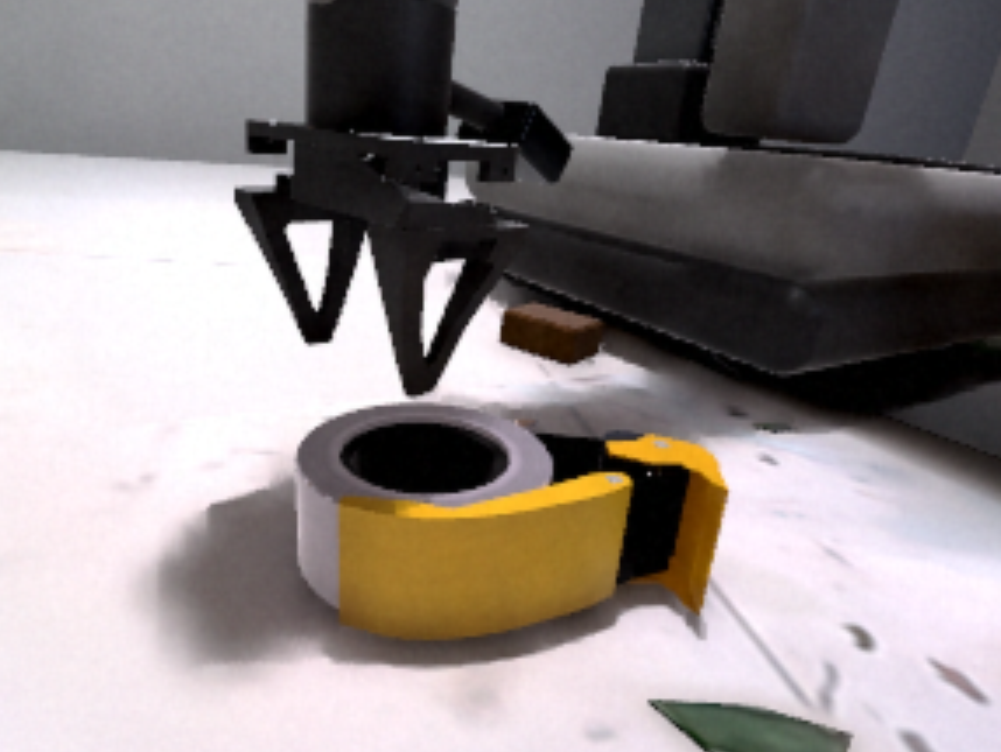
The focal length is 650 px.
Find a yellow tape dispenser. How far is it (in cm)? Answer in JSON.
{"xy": [400, 533], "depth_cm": 23.2}
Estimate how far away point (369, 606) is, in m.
0.246
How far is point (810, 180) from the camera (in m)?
0.450
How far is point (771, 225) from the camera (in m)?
0.466
